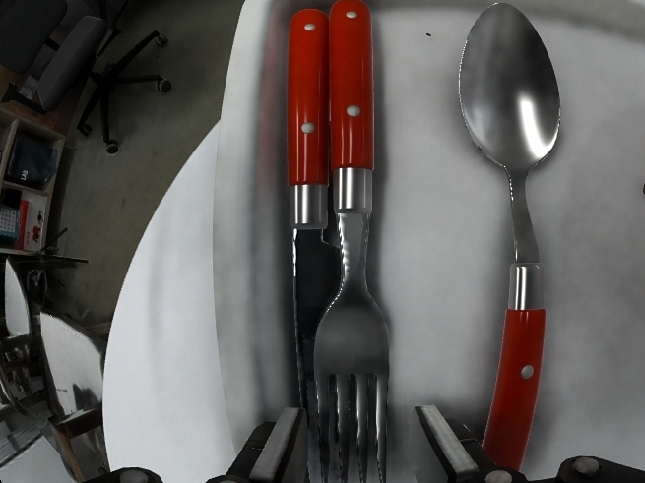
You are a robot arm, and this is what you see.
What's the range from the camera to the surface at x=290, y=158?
Approximately 9.4 cm.

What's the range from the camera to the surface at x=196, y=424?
Approximately 11.2 cm.

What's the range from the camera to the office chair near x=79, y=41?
Approximately 71.3 cm.

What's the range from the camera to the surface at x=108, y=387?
Approximately 12.9 cm.

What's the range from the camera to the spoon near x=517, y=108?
Approximately 8.2 cm.

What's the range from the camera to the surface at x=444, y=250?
Approximately 9.0 cm.

